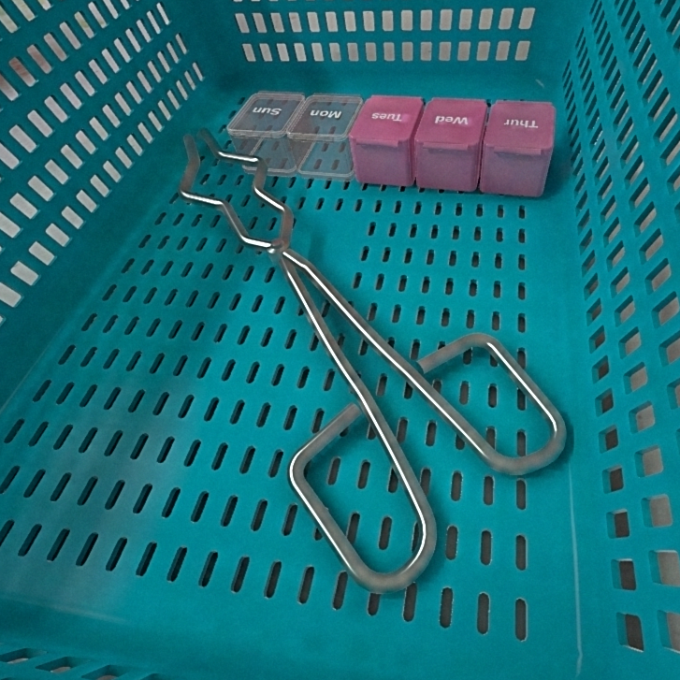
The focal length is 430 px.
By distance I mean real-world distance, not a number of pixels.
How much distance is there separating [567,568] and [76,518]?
137 mm

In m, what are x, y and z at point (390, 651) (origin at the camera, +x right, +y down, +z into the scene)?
(0.013, 0.074, 0.096)

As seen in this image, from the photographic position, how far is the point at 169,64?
9.87 inches

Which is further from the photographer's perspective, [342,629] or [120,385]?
[120,385]

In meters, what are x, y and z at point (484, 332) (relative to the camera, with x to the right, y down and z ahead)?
(0.053, -0.002, 0.144)

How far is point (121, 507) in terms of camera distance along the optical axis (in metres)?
0.134

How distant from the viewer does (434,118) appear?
187mm

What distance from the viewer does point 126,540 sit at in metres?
0.133

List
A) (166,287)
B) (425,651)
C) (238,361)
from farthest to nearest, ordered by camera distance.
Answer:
(166,287) > (238,361) > (425,651)

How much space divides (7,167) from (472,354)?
17.9 centimetres

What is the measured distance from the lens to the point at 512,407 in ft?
0.411

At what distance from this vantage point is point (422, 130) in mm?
183

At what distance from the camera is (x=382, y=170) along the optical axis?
196 mm

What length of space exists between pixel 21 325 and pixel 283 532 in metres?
0.127

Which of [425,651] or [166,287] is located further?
[166,287]

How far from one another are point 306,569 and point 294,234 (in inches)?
5.25

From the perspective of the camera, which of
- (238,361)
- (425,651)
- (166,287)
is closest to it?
(425,651)

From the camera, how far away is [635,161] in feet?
0.381

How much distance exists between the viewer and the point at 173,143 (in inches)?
9.75

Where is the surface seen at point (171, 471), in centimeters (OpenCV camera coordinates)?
(-4.8, 4.1, 13.7)

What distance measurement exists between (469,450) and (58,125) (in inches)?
7.98

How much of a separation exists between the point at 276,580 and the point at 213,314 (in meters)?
0.098
